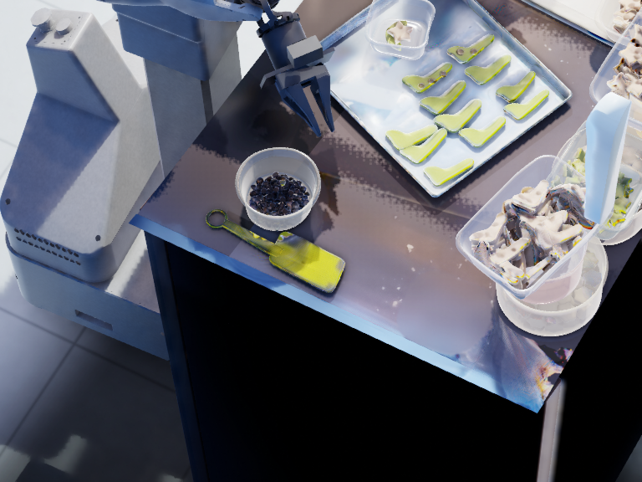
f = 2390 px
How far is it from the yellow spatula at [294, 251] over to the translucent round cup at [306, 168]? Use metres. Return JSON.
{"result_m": 0.12}
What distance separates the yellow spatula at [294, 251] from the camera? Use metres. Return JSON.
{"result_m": 3.27}
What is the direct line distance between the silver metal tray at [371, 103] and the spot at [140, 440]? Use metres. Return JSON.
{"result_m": 1.23}
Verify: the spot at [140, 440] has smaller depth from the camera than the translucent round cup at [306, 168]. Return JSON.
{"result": false}
